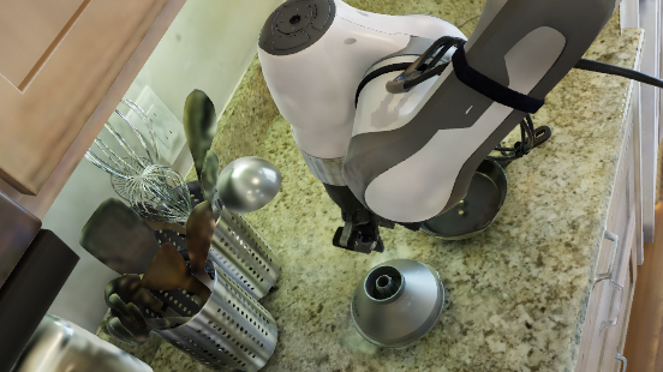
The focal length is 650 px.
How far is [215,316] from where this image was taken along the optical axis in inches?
33.63

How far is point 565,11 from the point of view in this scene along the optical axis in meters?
0.373

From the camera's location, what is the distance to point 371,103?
51.8 centimetres

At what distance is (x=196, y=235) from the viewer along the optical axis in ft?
2.858

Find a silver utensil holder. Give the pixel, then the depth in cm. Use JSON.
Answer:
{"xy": [264, 337], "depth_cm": 94.5}

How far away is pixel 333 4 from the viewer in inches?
21.05

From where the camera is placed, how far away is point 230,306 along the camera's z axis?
875 millimetres

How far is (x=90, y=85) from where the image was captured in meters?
0.571

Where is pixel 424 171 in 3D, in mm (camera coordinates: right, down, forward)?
(70, -10, 476)

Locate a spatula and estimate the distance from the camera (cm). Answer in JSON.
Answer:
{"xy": [111, 240], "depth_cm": 83.7}

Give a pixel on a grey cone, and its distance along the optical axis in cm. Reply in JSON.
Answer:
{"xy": [401, 285], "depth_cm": 85.0}

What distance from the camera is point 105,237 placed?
83.1 cm

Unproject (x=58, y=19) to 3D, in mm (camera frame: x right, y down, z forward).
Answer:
(-210, -128, 553)

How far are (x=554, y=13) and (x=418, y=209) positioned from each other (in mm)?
185

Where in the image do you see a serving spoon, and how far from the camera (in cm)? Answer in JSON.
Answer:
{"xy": [197, 130], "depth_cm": 94.2}

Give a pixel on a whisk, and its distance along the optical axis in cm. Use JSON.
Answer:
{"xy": [185, 219], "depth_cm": 94.4}
